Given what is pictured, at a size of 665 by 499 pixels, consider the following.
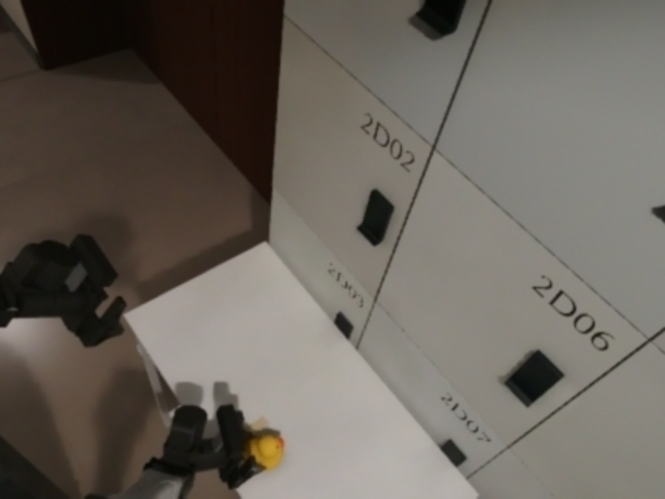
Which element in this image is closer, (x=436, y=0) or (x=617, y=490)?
(x=436, y=0)

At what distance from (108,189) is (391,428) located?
1.81 meters

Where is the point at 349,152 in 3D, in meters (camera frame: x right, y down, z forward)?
(0.031, -0.175, 0.970)

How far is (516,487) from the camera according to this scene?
1031 mm

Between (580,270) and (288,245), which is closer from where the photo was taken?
(580,270)

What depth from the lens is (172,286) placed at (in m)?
2.21

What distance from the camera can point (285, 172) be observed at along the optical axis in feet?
3.95

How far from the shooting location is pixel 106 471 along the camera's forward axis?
5.822ft

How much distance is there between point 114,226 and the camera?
2337 millimetres

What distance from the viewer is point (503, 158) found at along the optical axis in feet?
2.28

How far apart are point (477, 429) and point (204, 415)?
0.52 meters

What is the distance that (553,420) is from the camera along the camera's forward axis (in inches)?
33.54

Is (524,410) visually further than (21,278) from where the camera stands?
Yes

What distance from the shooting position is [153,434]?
6.104ft

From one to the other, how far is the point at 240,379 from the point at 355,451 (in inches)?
11.78

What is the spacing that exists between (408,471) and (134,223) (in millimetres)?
1683

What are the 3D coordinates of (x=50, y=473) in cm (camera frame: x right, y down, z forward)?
(-89.3, 70.9, 175.2)
